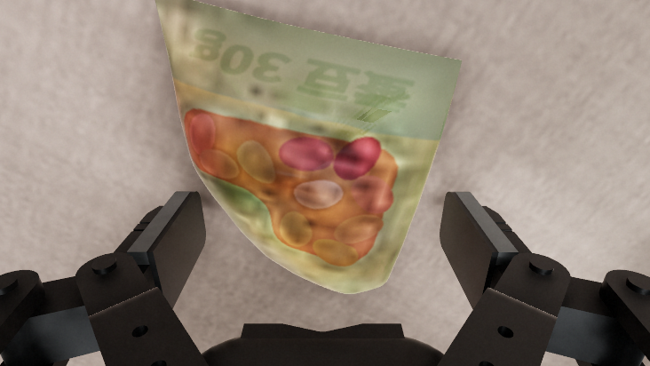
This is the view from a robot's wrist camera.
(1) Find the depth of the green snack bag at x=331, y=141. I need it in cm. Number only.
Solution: 11.0
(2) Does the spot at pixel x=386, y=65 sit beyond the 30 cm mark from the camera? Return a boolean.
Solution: false
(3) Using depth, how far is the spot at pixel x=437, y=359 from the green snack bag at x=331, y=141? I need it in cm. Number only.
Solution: 6.5
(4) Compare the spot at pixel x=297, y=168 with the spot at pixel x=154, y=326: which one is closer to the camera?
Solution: spot at pixel x=154, y=326
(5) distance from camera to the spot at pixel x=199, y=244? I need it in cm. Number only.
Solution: 12.6
